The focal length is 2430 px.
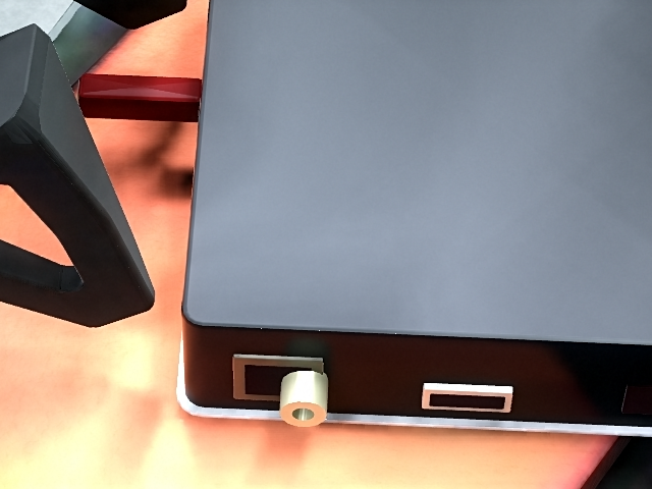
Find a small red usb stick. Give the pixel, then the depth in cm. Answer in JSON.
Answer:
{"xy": [176, 97], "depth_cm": 46.6}

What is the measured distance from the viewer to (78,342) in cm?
45.5

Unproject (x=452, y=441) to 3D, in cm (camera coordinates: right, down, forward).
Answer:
(2.3, 3.6, 44.3)

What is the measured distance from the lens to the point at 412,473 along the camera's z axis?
43.9 cm

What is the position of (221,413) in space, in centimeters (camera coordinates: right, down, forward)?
(-1.9, 3.1, 44.2)

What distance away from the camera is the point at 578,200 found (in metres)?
0.440

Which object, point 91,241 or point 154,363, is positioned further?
point 154,363

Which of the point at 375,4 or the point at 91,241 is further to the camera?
the point at 375,4

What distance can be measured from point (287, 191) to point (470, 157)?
0.113ft

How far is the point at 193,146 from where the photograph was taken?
0.484m

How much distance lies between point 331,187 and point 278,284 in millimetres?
24

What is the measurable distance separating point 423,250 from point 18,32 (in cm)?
9.2

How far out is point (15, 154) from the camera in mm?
373

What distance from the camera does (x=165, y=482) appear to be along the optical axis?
0.437m

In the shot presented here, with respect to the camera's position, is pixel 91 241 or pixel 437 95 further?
pixel 437 95

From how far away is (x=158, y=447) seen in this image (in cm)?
44.1

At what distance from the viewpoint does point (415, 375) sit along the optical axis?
43.2 cm

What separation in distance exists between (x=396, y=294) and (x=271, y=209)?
1.14 inches
